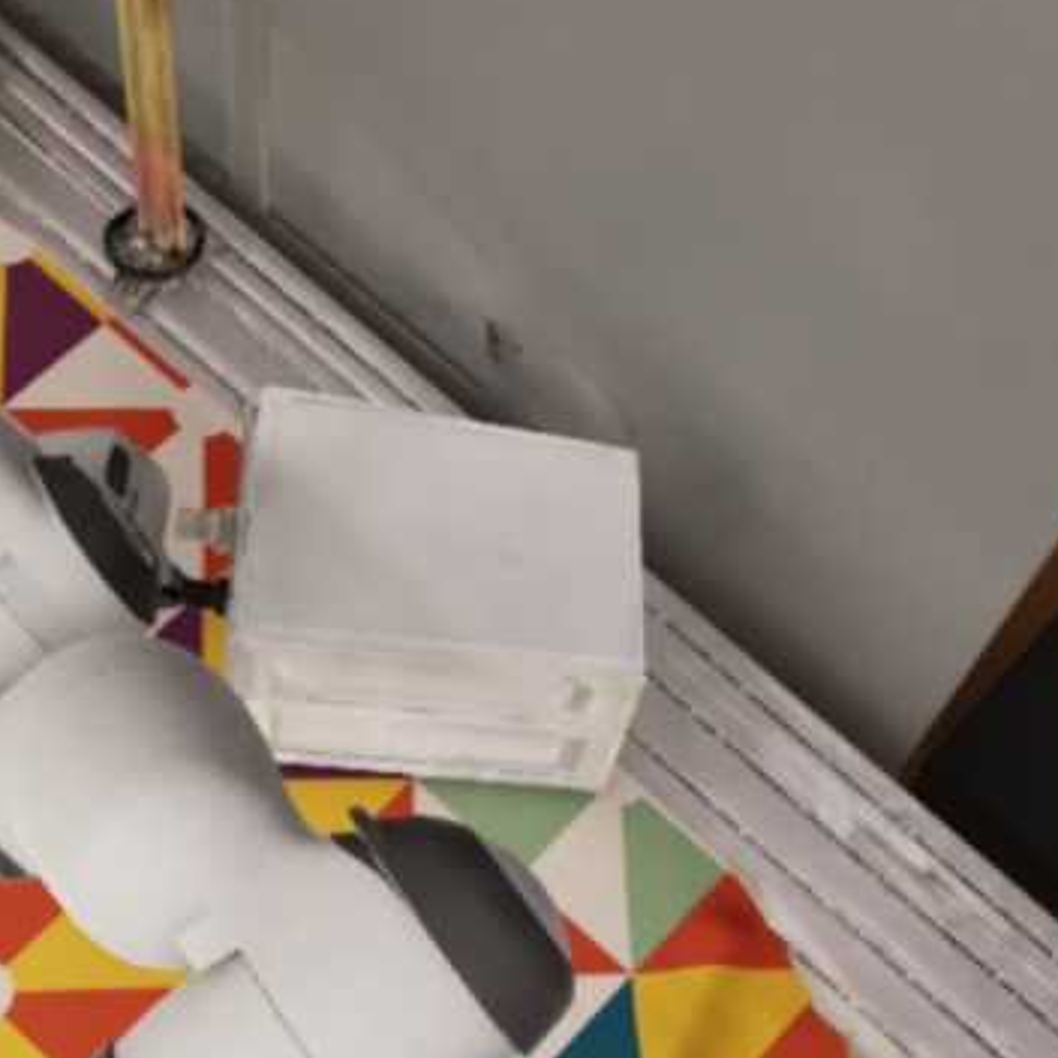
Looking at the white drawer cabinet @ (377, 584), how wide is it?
0.24 metres
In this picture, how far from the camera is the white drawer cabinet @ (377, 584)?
1.34 metres
